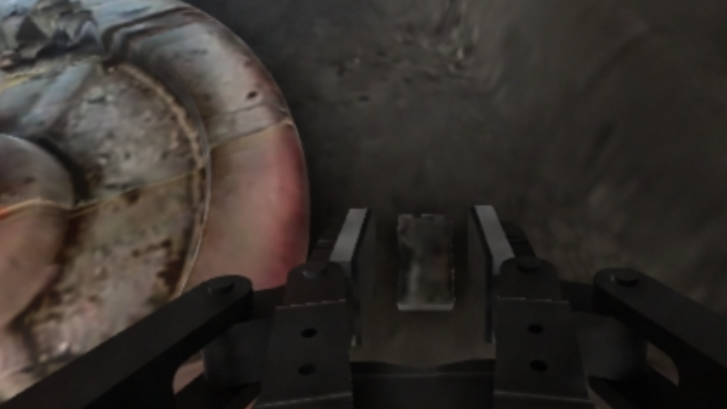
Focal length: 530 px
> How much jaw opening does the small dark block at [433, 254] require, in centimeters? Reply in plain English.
Best guess: 1.7cm.
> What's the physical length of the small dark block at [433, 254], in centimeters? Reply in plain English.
Somewhere around 3.0cm.
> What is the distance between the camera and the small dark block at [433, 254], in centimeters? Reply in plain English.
I'd say 16.3cm.
